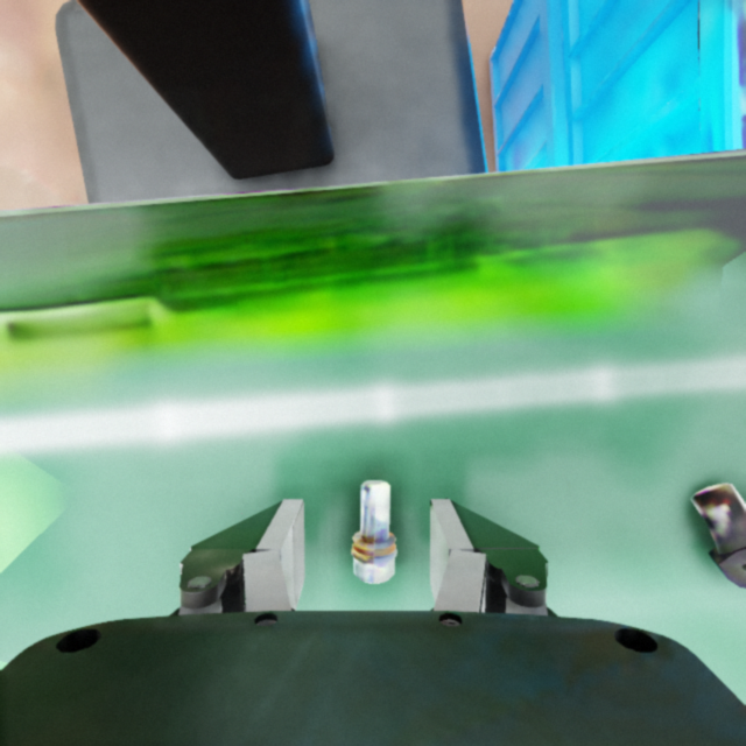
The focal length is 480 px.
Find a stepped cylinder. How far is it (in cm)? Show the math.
Pixel: (379, 563)
Edges: (374, 480), (374, 583)
Span in the image = 583 − 480 = 103 px
Real span ≈ 3.3 cm
Depth = focal length × real span ÷ span in the image = 480 × 3.3 ÷ 103 = 15.4 cm
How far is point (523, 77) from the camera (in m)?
0.72
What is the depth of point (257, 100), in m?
0.47
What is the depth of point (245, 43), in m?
0.38
